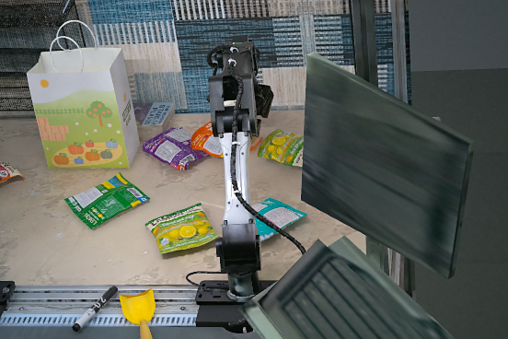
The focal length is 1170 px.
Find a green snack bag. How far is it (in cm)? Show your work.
Location: (117, 200)
Edges: (76, 214), (135, 185)
Size in pixels = sqrt((135 - 76)^2 + (214 - 185)^2) = 66 px
Real size: about 15.7 cm
Depth = focal length * real size / size in pixels = 1170 * 15.7 / 66 = 278.3 cm
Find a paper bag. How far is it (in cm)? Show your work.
Location: (74, 89)
Edges: (33, 106), (129, 88)
Size in pixels = sqrt((129 - 33)^2 + (106 - 88)^2) = 98 px
Real size: about 23.5 cm
Depth = focal length * real size / size in pixels = 1170 * 23.5 / 98 = 280.6 cm
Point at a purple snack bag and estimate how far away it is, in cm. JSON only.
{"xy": [170, 144], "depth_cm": 288.5}
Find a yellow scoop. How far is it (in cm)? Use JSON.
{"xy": [137, 312], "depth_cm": 242.7}
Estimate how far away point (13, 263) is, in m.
2.619
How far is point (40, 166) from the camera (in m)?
2.940
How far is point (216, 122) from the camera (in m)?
2.416
